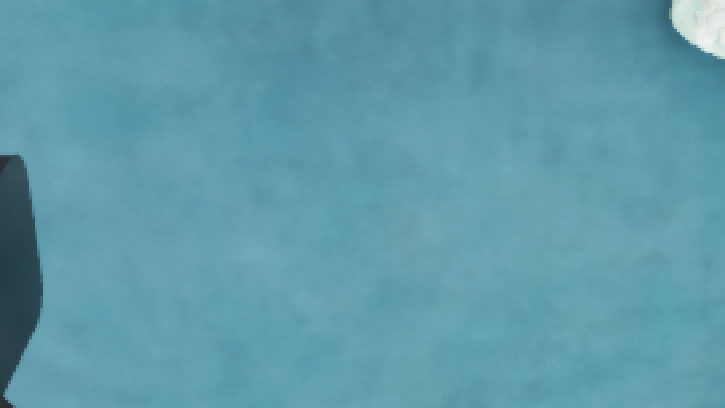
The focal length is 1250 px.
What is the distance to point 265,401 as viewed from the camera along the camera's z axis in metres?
0.39

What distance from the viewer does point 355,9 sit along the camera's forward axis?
0.33m

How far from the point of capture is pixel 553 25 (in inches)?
12.78

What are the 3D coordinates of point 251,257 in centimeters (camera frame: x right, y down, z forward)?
(-3.2, 1.5, 36.3)

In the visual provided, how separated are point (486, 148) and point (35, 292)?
207mm

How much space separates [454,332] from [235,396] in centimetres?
7.1

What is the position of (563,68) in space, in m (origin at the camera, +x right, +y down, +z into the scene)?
(0.054, -0.036, 0.330)

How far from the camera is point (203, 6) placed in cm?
32.7

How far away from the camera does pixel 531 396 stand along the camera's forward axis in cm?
38.3

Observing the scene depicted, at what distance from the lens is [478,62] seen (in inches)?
13.02

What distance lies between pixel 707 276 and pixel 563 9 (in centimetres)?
9.4

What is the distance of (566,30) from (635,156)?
0.139 feet

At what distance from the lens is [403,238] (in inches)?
14.09

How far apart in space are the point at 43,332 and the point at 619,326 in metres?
0.17

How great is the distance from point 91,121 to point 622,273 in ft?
0.51

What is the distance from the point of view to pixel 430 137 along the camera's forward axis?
1.122 ft

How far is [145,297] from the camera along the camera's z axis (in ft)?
1.22

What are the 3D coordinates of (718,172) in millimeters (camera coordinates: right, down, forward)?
(99, -9, 343)
